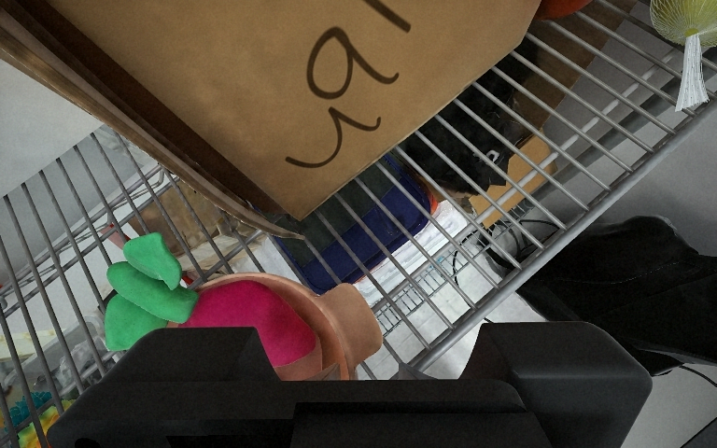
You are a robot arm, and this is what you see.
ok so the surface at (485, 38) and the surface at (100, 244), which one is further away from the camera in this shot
the surface at (100, 244)
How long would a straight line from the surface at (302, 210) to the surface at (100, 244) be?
0.19m
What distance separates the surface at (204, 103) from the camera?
0.10m
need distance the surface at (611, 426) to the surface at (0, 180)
0.43m
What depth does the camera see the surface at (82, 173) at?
1.04m
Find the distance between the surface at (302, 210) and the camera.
0.20m
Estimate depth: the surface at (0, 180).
0.26m
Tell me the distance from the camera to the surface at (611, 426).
0.04m
